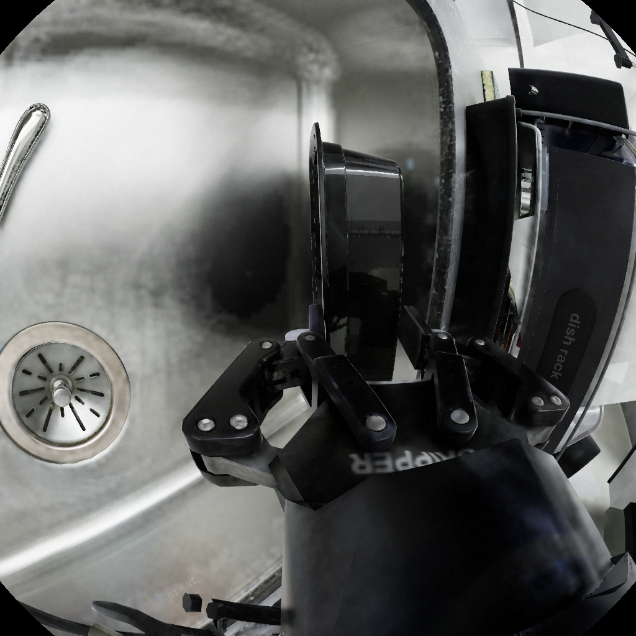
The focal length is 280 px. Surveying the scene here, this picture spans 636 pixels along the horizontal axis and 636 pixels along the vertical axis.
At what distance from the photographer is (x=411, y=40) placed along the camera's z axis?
14.5cm

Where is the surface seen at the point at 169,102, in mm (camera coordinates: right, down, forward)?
(-104, -152, 140)

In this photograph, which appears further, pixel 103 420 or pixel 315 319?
pixel 103 420

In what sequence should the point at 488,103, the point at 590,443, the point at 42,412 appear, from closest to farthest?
the point at 42,412, the point at 488,103, the point at 590,443

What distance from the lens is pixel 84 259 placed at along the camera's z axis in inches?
5.29

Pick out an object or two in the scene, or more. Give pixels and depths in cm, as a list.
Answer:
- black tray (341,267): 14.7 cm
- sink strainer (64,398): 14.2 cm

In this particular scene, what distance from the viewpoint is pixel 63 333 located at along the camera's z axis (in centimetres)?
13.5

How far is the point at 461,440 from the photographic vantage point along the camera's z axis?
0.07m

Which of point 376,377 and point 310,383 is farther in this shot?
point 376,377

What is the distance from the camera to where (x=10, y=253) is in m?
0.09

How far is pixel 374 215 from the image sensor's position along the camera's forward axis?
0.471 ft

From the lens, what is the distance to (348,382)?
8.9cm

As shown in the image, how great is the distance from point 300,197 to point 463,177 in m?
0.15

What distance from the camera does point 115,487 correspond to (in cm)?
17.0

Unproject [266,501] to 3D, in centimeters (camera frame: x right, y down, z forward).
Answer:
(-4.6, 16.4, 21.6)

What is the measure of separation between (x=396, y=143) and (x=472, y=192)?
3.07 inches

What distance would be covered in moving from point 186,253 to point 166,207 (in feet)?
0.13

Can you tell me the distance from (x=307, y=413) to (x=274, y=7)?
41.3cm
